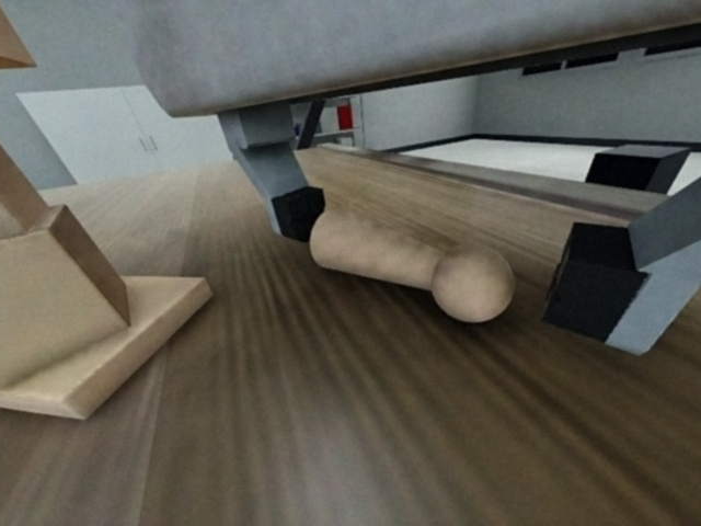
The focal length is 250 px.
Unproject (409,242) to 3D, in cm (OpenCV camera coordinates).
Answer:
(1.8, -0.6, 7.2)

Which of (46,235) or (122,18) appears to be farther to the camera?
(122,18)

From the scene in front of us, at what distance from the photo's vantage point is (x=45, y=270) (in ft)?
0.19

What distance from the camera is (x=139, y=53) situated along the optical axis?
8.5 cm

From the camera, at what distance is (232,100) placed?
0.218 feet

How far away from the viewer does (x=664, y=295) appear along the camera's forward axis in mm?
34

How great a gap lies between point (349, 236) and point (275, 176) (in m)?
0.04

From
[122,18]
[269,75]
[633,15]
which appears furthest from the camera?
[122,18]

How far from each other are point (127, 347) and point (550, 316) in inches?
3.90

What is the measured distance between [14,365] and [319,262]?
75mm

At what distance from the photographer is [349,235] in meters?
0.08

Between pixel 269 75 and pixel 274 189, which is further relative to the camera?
pixel 274 189

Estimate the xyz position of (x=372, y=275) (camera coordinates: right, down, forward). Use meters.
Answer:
(0.008, 0.004, 0.078)

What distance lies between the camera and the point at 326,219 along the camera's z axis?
0.276ft

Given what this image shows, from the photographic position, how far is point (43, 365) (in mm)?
62

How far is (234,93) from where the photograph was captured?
6.4 centimetres

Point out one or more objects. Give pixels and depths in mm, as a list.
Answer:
- wooden cube [76,301]: 62 mm
- flat square wooden block [67,376]: 59 mm

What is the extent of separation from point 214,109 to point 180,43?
0.050 ft
